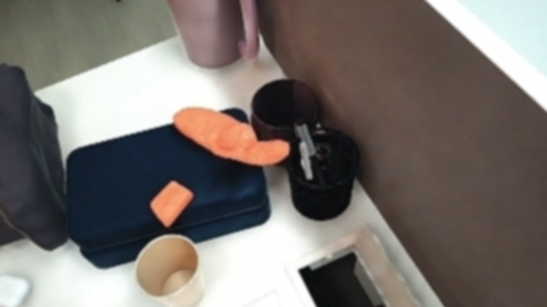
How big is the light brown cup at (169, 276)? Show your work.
Actual span ≈ 8.1 cm
Endpoints: (169, 234), (169, 305)
Span in pixels = 305 - 234 = 71 px
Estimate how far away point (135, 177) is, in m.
0.597
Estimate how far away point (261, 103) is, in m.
0.651
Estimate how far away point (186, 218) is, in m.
0.573
